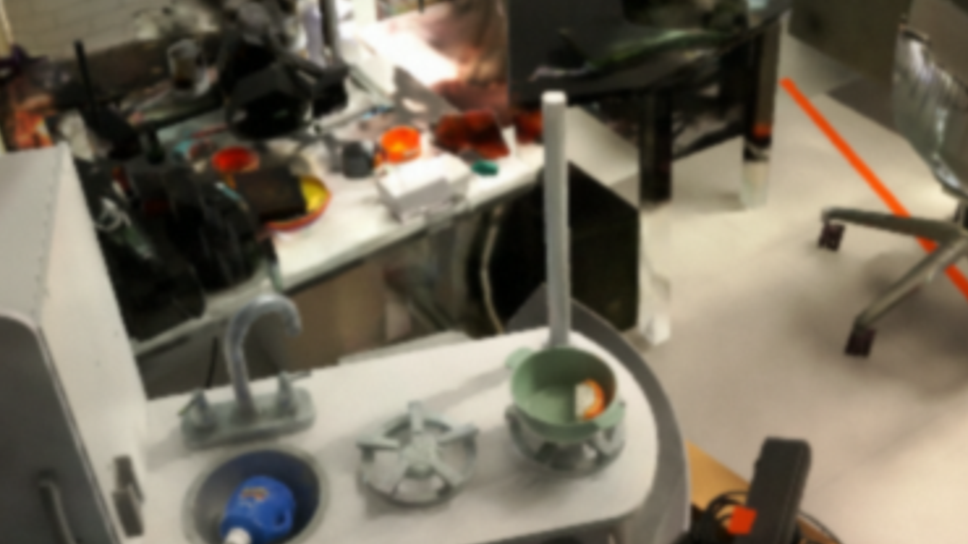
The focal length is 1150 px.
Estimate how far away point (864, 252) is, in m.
2.890
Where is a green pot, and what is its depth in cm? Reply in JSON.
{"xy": [555, 391], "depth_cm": 132.0}
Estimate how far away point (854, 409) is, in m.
2.473
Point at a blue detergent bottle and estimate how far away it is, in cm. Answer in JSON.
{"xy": [249, 511], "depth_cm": 123.6}
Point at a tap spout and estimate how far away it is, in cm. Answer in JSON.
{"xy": [291, 328], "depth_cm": 134.3}
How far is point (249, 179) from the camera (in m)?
2.115
